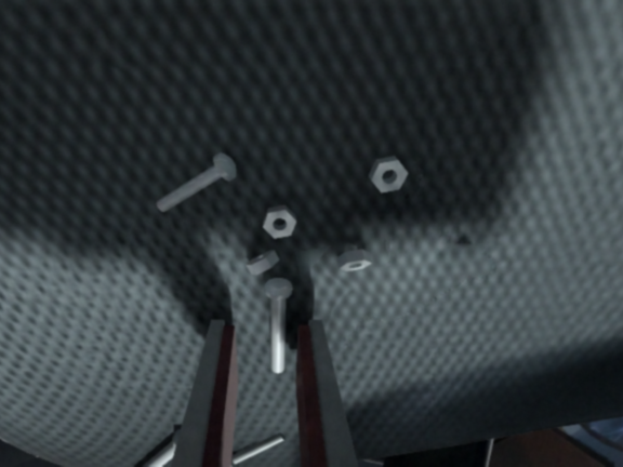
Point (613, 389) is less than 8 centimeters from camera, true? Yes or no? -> No
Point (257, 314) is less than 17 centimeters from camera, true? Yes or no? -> Yes
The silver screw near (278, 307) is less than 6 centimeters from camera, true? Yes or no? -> No
